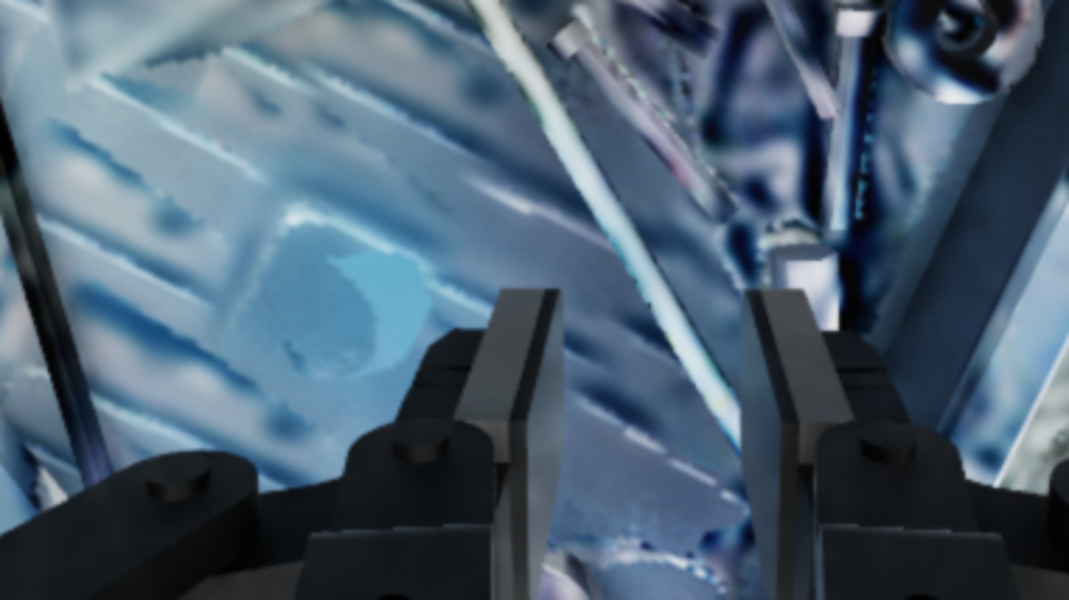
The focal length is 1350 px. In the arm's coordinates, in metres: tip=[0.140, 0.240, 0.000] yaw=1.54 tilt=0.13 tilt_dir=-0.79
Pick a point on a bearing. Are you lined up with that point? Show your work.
Bearing: pixel (907, 18)
Going straight down, the gripper lands at: (691, 154)
Offset right in the image ≈ 0.034 m
Offset up in the image ≈ 0.024 m
Image right, in the arm's axes = (cos(yaw), sin(yaw)) = (cos(1.54), sin(1.54)) = (0.031, 1.000)
Image up, in the arm's axes = (-sin(yaw), cos(yaw)) = (-1.000, 0.031)
Move = offset right × image right + offset up × image up = 0.034 × (0.031, 1.000) + 0.024 × (-1.000, 0.031) = (-0.023, 0.035) m
Target = tip + move = (0.140, 0.240) + (-0.023, 0.035) = (0.117, 0.275) m
Length of the move = √((-0.023)² + 0.035²) = 0.042 m
Lined up (within 0.02 m)? 0.042 ≥ 0.02, so no
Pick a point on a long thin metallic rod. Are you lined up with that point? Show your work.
Long thin metallic rod: pixel (9, 169)
Going straight down, the gripper lands at: (691, 154)
Offset right in the image ≈ -0.113 m
Offset up in the image ≈ -0.003 m
Image right, in the arm's axes = (cos(yaw), sin(yaw)) = (cos(1.54), sin(1.54)) = (0.031, 1.000)
Image up, in the arm's axes = (-sin(yaw), cos(yaw)) = (-1.000, 0.031)
Move = offset right × image right + offset up × image up = -0.113 × (0.031, 1.000) + (-0.003) × (-1.000, 0.031) = (-0.001, -0.113) m
Target = tip + move = (0.140, 0.240) + (-0.001, -0.113) = (0.139, 0.127) m
Length of the move = √((-0.001)² + (-0.113)²) = 0.113 m
Lined up (within 0.02 m)? 0.113 ≥ 0.02, so no
